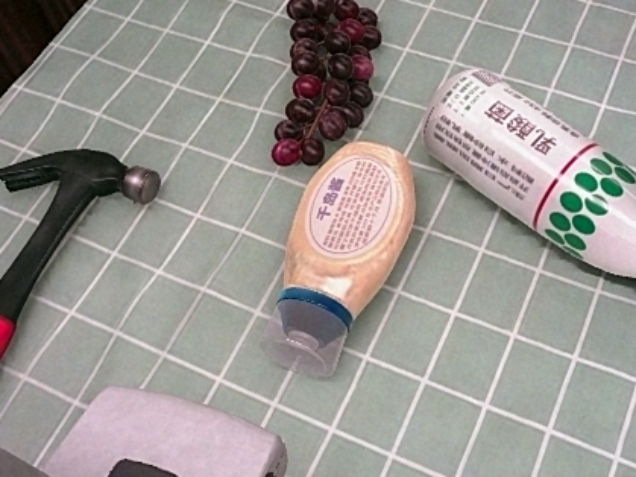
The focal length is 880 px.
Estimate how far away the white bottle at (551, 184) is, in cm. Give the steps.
Physical size ≈ 6.6 cm
Edges: (525, 223), (585, 136)
Size in pixels = sqrt((585 - 525)^2 + (223 - 136)^2) = 106 px
Distance from the camera = focal length * physical size / size in pixels = 880 * 6.6 / 106 = 54.8 cm
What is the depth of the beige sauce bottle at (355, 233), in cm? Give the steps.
Physical size ≈ 7.1 cm
Edges: (296, 211), (400, 251)
Size in pixels = sqrt((400 - 296)^2 + (251 - 211)^2) = 111 px
Distance from the camera = focal length * physical size / size in pixels = 880 * 7.1 / 111 = 56.3 cm
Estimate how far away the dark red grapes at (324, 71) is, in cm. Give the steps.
Physical size ≈ 5.8 cm
Edges: (291, 68), (371, 77)
Size in pixels = sqrt((371 - 291)^2 + (77 - 68)^2) = 81 px
Distance from the camera = focal length * physical size / size in pixels = 880 * 5.8 / 81 = 63.0 cm
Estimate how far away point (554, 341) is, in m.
0.535
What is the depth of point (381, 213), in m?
0.549
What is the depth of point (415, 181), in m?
0.612
